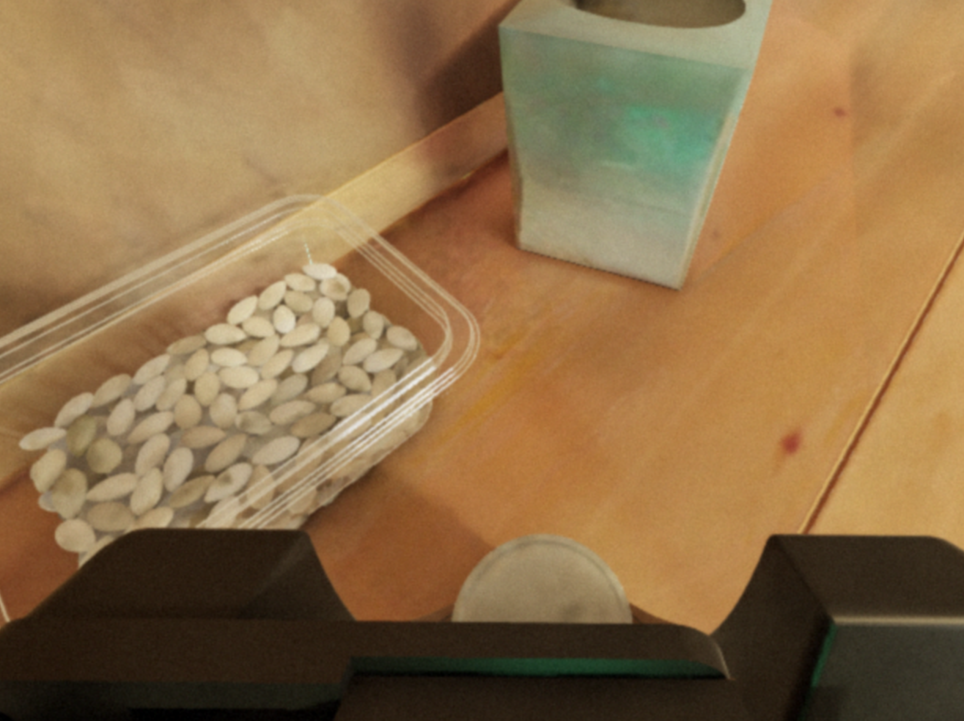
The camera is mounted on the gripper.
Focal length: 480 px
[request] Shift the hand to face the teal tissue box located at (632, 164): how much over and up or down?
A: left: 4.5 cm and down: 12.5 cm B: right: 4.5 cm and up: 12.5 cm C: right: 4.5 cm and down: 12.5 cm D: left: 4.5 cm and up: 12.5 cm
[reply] B
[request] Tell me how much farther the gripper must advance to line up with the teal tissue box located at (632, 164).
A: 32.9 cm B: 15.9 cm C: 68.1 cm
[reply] B
